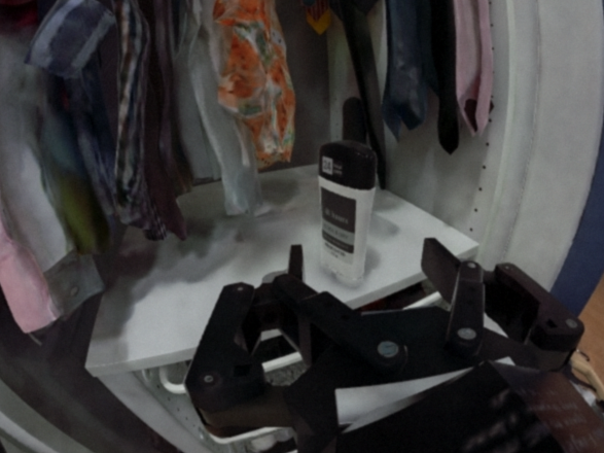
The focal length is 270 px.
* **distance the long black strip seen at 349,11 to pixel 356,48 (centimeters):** 7
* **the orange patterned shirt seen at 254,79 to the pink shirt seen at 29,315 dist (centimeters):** 30
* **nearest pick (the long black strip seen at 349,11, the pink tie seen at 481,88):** pink tie
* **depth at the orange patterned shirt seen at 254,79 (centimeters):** 27
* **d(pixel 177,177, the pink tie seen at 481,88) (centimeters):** 34
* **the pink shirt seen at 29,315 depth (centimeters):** 11
